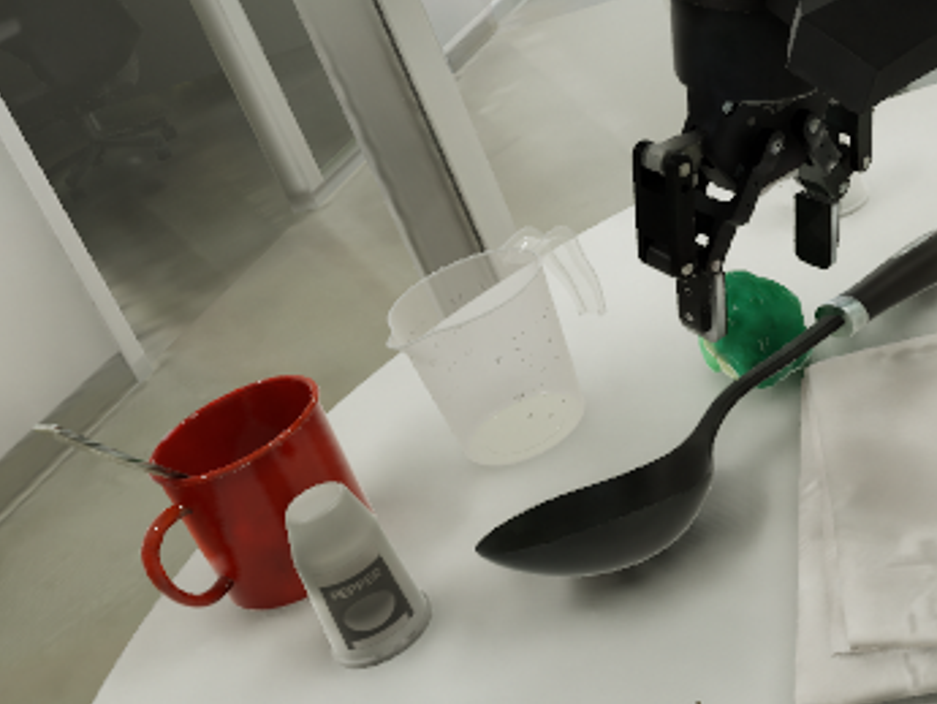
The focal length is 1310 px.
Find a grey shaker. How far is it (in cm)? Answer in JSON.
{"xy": [362, 604], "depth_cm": 53.9}
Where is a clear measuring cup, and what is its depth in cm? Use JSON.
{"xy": [487, 387], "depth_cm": 63.1}
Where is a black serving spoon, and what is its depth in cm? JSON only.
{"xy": [639, 528], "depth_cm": 51.1}
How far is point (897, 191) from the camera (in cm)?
78.5
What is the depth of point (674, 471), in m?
0.573
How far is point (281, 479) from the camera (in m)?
0.591
